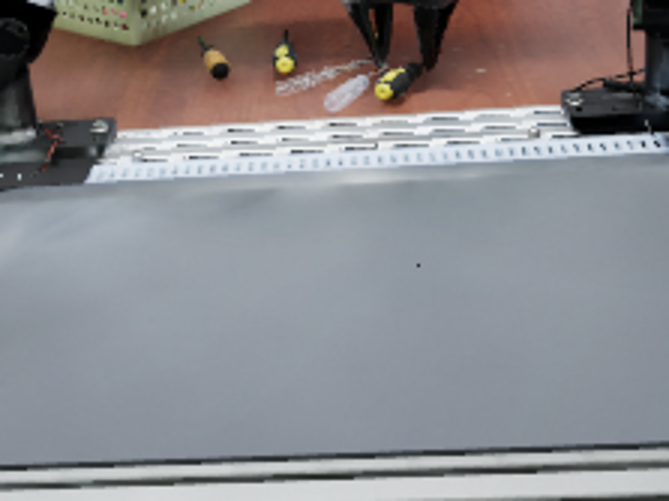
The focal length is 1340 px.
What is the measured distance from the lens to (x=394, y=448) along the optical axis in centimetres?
77.6

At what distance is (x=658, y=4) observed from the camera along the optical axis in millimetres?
1163

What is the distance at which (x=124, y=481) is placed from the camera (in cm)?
77.8

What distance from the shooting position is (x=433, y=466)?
765mm

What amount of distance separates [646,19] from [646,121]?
88 mm

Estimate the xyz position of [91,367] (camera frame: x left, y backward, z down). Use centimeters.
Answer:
(15.9, -87.5, 7.7)

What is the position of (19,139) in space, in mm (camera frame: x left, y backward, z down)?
(283, -1194, -100)

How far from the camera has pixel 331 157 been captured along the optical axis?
116.8 centimetres

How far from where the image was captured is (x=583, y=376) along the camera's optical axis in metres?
0.831

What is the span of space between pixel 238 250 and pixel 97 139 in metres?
0.263

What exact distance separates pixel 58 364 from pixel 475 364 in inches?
10.71

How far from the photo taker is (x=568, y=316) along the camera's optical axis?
89.6cm

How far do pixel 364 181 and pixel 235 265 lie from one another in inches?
6.66

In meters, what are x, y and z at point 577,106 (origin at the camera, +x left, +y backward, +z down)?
(-0.215, -1.193, -0.127)

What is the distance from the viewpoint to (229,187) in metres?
1.118

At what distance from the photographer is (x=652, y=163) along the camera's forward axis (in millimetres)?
1106
